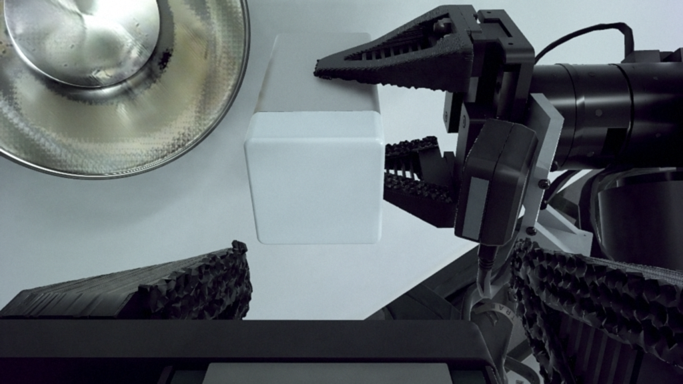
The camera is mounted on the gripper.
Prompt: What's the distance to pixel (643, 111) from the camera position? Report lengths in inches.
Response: 10.0 inches

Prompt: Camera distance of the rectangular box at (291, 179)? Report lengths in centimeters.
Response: 22.4 centimeters

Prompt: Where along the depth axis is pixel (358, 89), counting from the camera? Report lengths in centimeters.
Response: 25.0 centimeters

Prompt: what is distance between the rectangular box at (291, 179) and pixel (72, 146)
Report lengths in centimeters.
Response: 17.9 centimeters

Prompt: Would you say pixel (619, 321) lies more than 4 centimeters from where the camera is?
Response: Yes

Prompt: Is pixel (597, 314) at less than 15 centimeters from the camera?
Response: Yes

